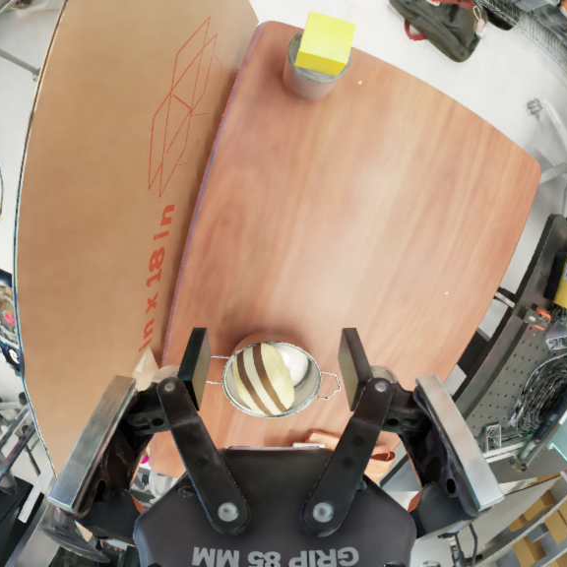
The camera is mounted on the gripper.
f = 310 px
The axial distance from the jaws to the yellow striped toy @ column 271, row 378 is 4.5 cm.
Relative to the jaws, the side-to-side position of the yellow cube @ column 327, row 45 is 3.0 cm to the right.
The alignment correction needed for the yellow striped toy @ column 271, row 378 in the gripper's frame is 0.3 cm to the left and 8.3 cm down.
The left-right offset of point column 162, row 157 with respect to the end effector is 8.6 cm to the left.
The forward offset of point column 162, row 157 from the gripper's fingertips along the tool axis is 10.6 cm.
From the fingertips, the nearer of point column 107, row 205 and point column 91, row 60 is point column 107, row 205.
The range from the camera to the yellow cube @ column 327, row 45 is 13.9 cm.
